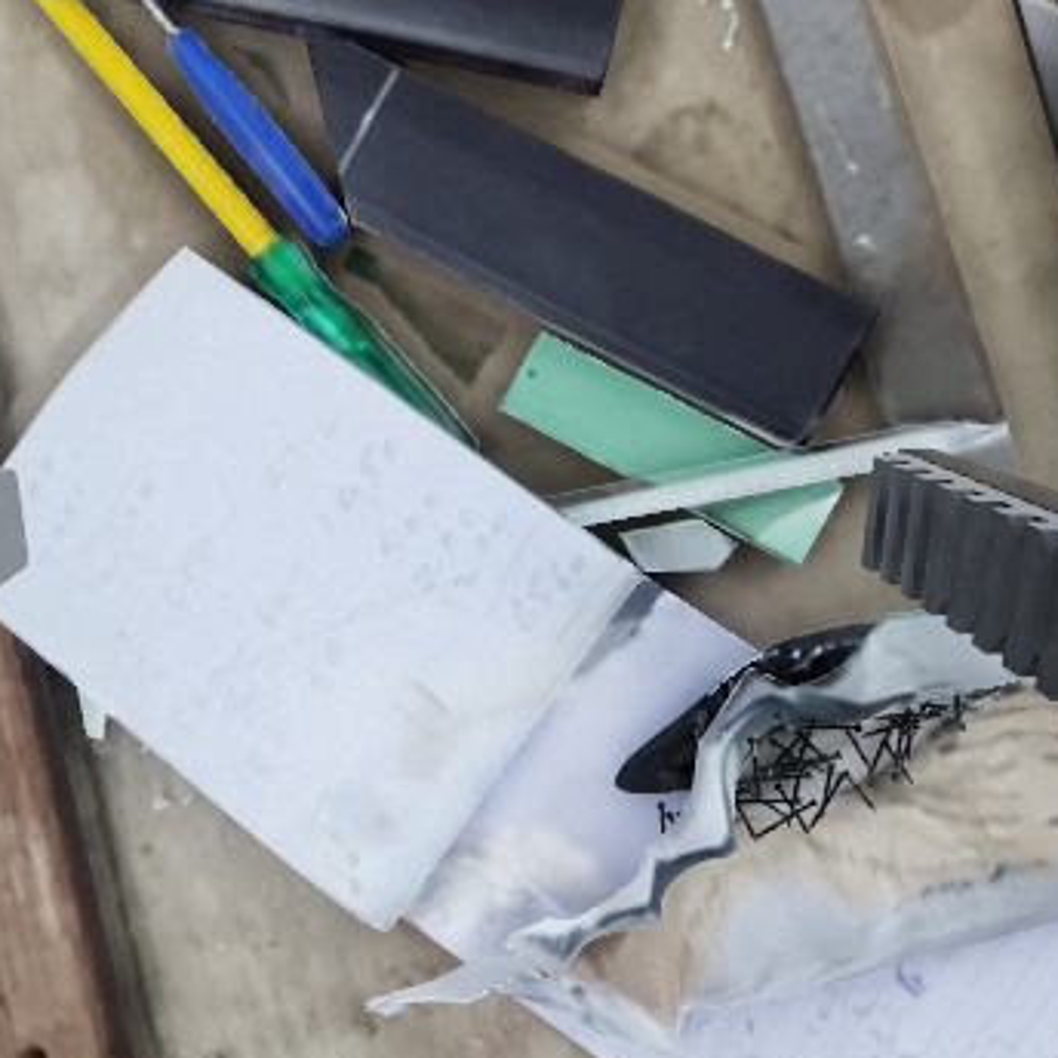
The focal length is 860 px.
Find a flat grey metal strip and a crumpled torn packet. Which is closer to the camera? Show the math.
Flat grey metal strip: at (911, 250), depth ≈ 21.7 cm
Crumpled torn packet: at (1028, 828), depth ≈ 19.4 cm
Depths: 19.4 < 21.7
Answer: crumpled torn packet
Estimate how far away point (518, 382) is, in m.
0.218
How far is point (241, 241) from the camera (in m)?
0.224
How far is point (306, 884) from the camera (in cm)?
23.0
